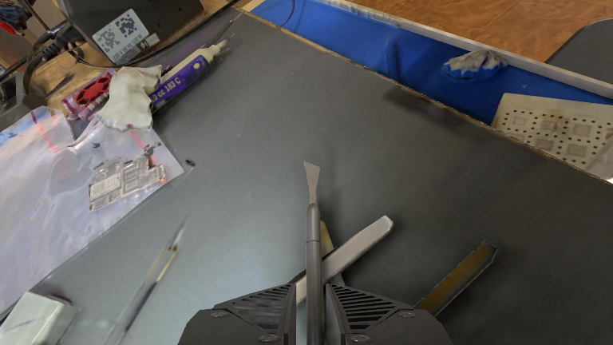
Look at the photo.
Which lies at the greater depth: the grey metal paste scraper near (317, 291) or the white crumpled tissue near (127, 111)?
The white crumpled tissue is deeper.

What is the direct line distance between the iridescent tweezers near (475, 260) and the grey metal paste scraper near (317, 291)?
I get 3 inches.

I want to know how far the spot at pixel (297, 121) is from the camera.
Approximately 10 inches.

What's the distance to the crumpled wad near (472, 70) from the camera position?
The depth is 13 inches.

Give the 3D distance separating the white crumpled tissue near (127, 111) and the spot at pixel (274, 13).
About 13 inches, straight-line.

